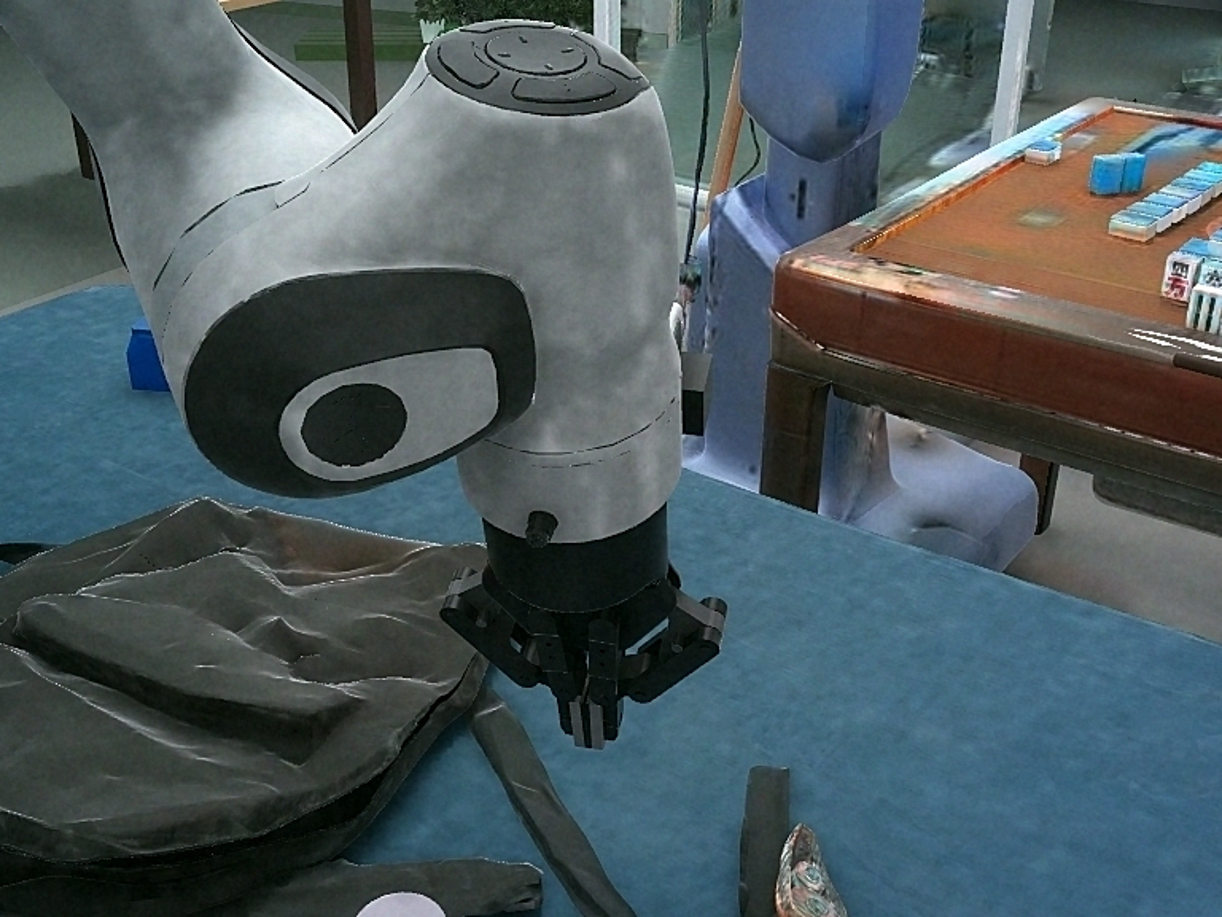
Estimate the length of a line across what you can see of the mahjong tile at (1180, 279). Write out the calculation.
Real size ≈ 4.8 cm
Edge pixels: (1175, 299), (1187, 253)
Apparent size = √((1187 − 1175)² + (299 − 253)²) = 48 px
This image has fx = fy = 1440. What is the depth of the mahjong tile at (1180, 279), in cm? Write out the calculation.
Depth = focal length × real size ÷ apparent size = 1440 × 4.8 ÷ 48 = 144.0 cm
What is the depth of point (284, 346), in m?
0.420
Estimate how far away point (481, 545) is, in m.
1.005
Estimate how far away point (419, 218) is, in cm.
43.0
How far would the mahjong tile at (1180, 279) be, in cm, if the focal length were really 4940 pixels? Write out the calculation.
Depth = focal length × real size ÷ apparent size = 4940 × 4.8 ÷ 48 = 494.0 cm
